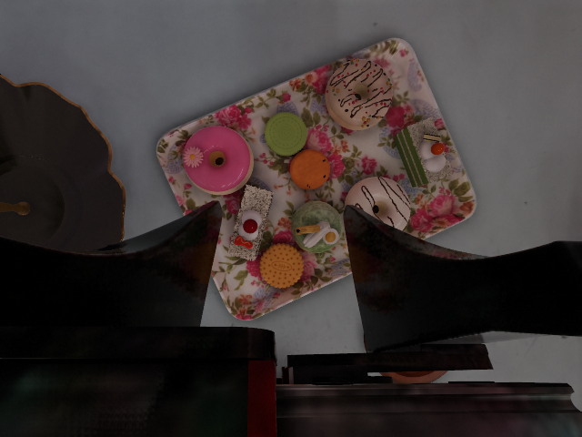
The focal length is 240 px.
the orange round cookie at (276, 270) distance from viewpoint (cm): 26.6
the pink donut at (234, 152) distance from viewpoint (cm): 24.4
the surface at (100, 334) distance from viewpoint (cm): 2.6
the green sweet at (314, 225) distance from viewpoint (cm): 23.4
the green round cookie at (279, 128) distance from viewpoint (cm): 26.6
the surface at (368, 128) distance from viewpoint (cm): 27.9
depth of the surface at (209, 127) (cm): 24.5
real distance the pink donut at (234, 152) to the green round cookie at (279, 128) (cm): 5.9
